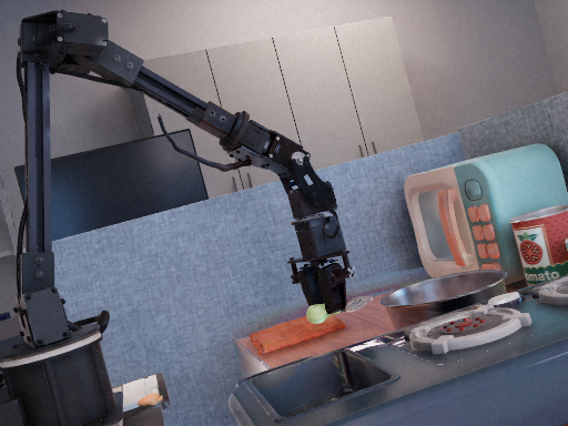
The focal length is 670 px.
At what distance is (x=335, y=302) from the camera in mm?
741

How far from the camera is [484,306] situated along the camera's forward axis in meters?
0.51

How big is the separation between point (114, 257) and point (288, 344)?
350 millimetres

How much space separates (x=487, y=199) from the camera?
2.498 ft

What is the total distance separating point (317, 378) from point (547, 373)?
0.17 meters

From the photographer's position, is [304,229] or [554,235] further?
[304,229]

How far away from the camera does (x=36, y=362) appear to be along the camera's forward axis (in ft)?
1.88

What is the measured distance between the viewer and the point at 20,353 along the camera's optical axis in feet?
1.90

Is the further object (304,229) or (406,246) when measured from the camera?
(406,246)

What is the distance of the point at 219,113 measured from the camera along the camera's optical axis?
70.5 centimetres

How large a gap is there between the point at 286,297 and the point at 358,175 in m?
0.21

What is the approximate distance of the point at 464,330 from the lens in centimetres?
46.6

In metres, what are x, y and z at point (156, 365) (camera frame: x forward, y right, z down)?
(1.000, -0.189, 0.228)

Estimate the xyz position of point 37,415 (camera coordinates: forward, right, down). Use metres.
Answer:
(0.577, -0.213, 0.174)

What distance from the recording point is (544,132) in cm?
80.8

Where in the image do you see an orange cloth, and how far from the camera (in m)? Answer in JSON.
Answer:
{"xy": [302, 331], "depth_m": 0.785}

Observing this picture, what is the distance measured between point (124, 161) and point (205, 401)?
4.682ft
